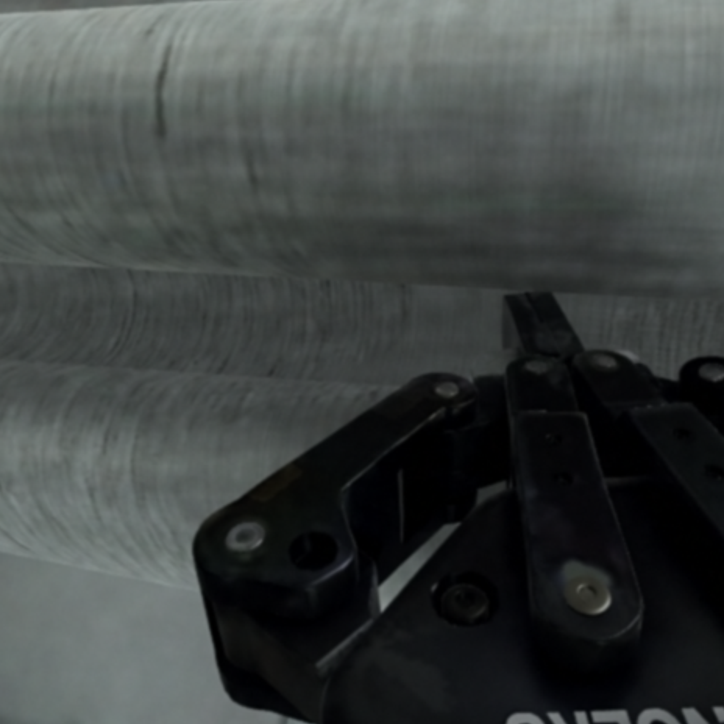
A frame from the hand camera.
Which has the larger depth value, pixel (214, 42) or pixel (258, 567)?
pixel (214, 42)

I'd like to know the distance between pixel (258, 567) and pixel (328, 11). In inches, please.
3.7

Let me know the depth of pixel (139, 286). In inches, please.
12.3

From where this photo was taken, how far away is pixel (392, 38) in inches?
4.3

is pixel (442, 398) more distant from the lens than pixel (130, 601)
No.

